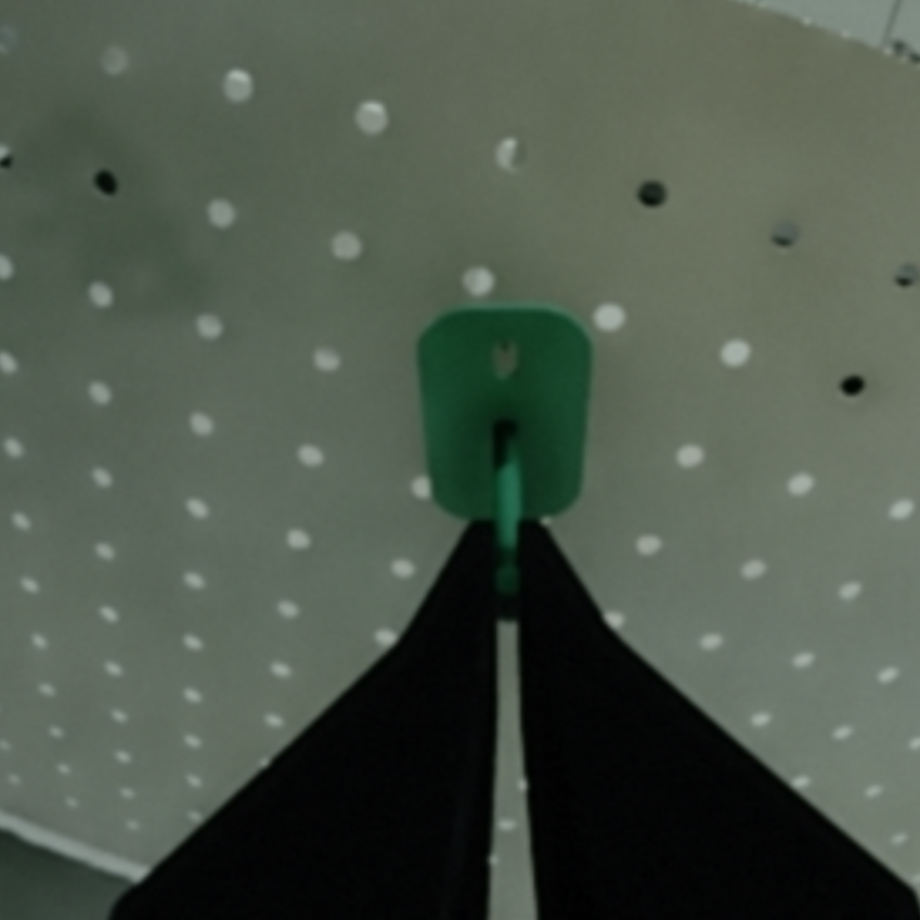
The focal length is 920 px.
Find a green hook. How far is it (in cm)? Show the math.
Pixel: (508, 434)
Opposite edges: (426, 465), (584, 465)
Size in the image = 584 − 426 = 158 px
Actual size ≈ 2.4 cm
Distance = focal length × actual size / size in the image = 920 × 2.4 / 158 = 14.0 cm
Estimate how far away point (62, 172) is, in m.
0.169
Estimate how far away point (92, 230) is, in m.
0.175
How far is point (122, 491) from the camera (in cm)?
21.0
